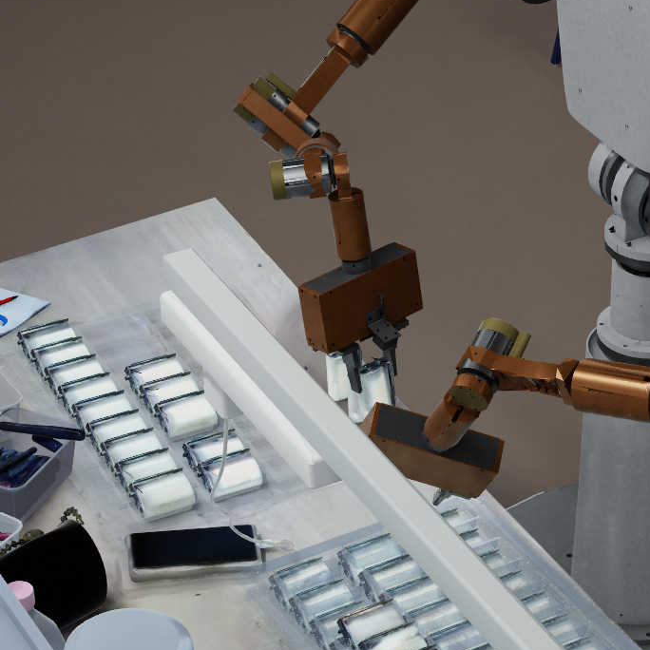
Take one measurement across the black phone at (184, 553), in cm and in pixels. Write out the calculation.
Physical size ≈ 16.2 cm
Opposite edges: (127, 558), (260, 548)
Size in the image = √((260 − 127)² + (558 − 548)²) = 133 px
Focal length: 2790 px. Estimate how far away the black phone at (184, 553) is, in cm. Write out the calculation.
Distance from the camera = focal length × physical size / size in the image = 2790 × 16.2 / 133 = 339.8 cm
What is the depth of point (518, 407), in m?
5.004
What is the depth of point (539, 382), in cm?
303.1
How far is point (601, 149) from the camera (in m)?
3.637
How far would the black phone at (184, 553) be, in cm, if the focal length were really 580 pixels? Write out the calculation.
Distance from the camera = focal length × physical size / size in the image = 580 × 16.2 / 133 = 70.6 cm
